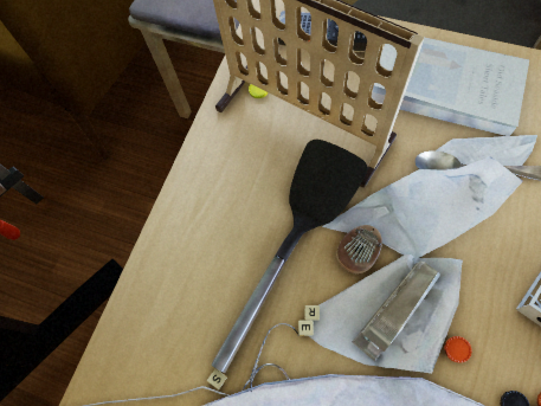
Prompt: Depth reading at the black spatula seen at [314, 203], in inches? Roughly is fine. Don't use digits.
Response: twenty-five inches

Prompt: Am I right that the paperback seen at [455, 85] is closer to the camera than the white napkin seen at [472, 192], or not? Return a boolean.
Response: false

Prompt: Would you say the surface at [187, 276] is behind the surface at [337, 1], depth-wise, from the camera's view? Return a boolean.
Response: true

Prompt: What's the camera depth reading for the surface at [372, 216], in inches? Roughly is fine. Don't use digits.
Response: twenty-four inches

Prompt: Depth estimate for the surface at [410, 109], please. Answer in inches. Roughly is fine. Don't use digits.
Response: twenty-seven inches

